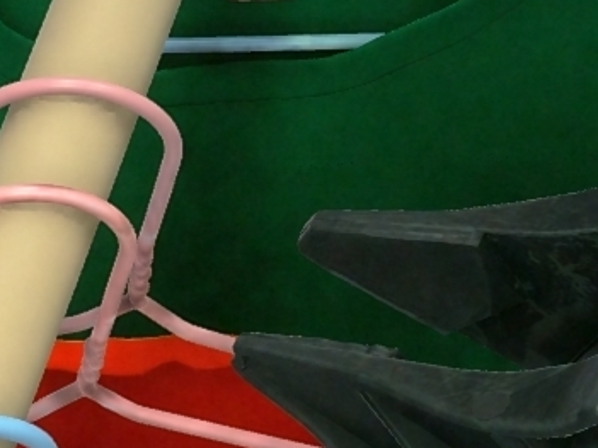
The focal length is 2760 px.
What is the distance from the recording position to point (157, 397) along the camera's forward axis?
87.3cm

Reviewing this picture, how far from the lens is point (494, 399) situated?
2.140 feet

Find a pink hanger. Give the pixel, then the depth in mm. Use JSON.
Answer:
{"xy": [172, 162], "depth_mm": 689}

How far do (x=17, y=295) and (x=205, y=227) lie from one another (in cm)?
38.2

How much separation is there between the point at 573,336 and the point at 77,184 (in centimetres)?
14.2

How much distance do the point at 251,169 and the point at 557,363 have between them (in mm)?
286

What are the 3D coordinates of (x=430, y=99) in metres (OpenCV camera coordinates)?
(0.046, -0.043, 0.962)

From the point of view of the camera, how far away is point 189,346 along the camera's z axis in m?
0.83

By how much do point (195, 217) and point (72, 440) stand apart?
15.1cm

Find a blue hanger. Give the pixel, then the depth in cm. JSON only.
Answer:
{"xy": [36, 442], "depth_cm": 62.7}

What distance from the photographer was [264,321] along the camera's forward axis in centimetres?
108.9

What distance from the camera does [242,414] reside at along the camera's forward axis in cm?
87.5

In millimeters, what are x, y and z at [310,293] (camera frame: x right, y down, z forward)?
(5, 27, 1078)

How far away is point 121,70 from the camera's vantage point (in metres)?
0.68

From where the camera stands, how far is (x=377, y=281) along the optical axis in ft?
2.38

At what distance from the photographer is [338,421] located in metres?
0.70
